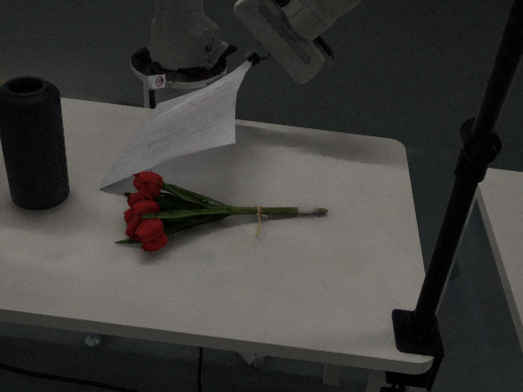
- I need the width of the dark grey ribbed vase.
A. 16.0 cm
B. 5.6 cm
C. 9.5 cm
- C
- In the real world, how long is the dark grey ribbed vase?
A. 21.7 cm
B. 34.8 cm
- A
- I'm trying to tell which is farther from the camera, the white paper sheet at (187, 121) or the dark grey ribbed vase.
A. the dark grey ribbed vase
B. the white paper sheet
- B
